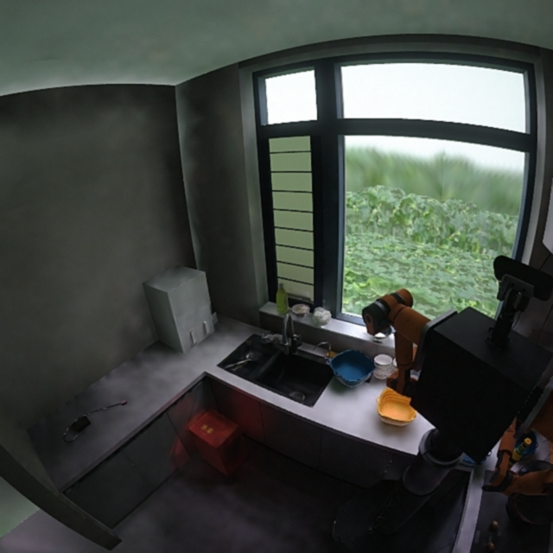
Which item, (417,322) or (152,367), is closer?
(417,322)

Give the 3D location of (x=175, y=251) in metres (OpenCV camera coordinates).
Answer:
(-0.801, -0.196, 2.183)

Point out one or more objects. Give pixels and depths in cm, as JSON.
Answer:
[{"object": "gooseneck tap", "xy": [295, 344], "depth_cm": 193.5}, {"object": "large dark teal basin", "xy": [345, 367], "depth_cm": 177.8}, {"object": "red box", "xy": [225, 437], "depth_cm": 161.4}]

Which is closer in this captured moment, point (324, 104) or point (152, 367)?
point (324, 104)

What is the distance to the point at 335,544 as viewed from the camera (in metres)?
1.195

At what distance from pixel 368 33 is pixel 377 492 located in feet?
7.860

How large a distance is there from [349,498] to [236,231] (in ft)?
6.723

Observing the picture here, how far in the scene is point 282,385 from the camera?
1.972 metres

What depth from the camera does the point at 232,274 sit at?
2201 millimetres

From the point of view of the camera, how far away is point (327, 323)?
192.0 cm

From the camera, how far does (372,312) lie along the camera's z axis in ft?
2.617

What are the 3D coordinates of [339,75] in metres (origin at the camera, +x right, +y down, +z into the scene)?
(0.370, -1.186, 1.379)

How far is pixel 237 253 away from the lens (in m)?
2.083

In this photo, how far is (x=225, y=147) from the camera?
176.3 cm

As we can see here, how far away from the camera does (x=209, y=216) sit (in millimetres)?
2092

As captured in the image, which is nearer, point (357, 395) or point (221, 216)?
point (357, 395)

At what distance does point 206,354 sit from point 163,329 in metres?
0.378

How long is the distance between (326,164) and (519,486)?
174.3 cm
